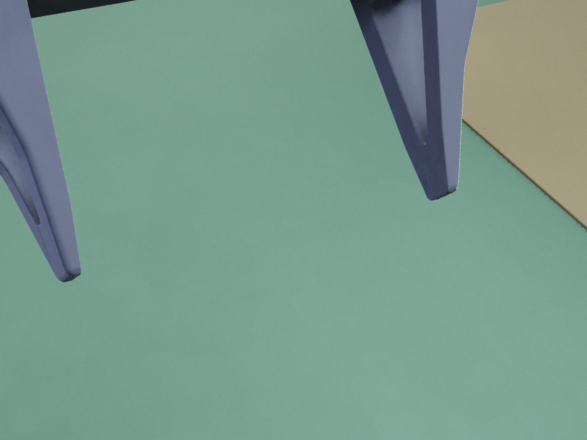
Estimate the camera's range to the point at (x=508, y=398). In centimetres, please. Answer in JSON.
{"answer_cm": 184}
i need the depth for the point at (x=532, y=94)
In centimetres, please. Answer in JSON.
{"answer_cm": 238}
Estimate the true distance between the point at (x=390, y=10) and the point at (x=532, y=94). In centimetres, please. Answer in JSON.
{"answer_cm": 191}
